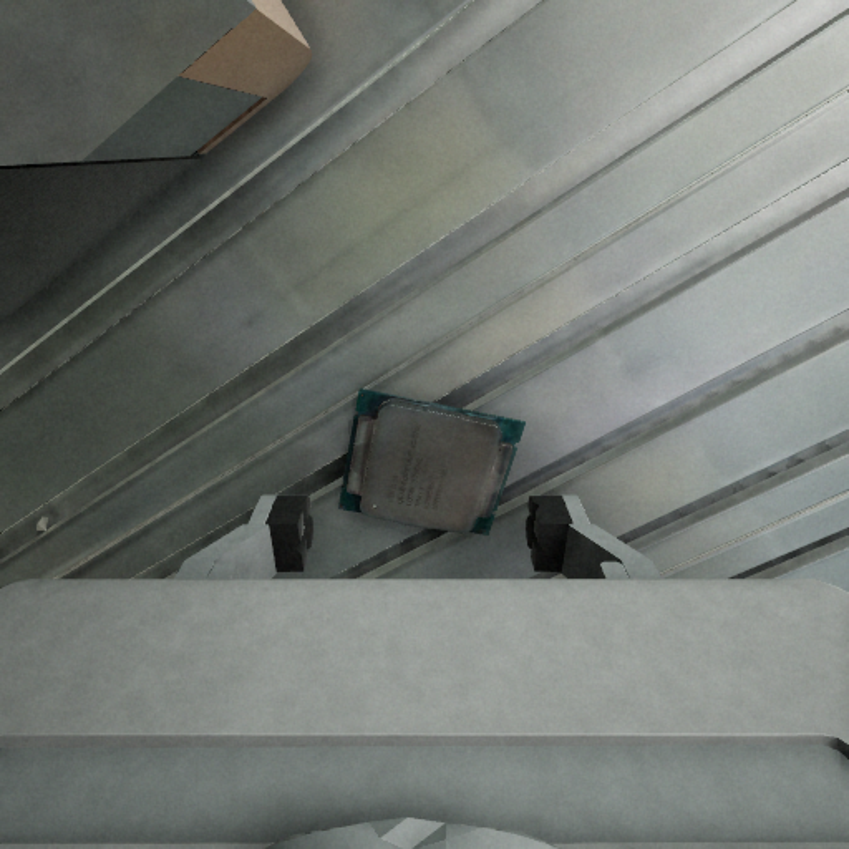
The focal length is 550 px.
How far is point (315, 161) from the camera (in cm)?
14.6
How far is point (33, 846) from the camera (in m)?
0.08
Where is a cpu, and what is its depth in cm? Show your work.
Pixel: (436, 470)
Endpoints: (348, 449), (505, 481)
Size in the image = sqrt((505 - 348)**2 + (481 - 449)**2) = 160 px
True size ~ 5.2 cm
Depth = focal length * true size / size in the image = 550 * 5.2 / 160 = 17.9 cm
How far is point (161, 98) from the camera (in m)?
0.09
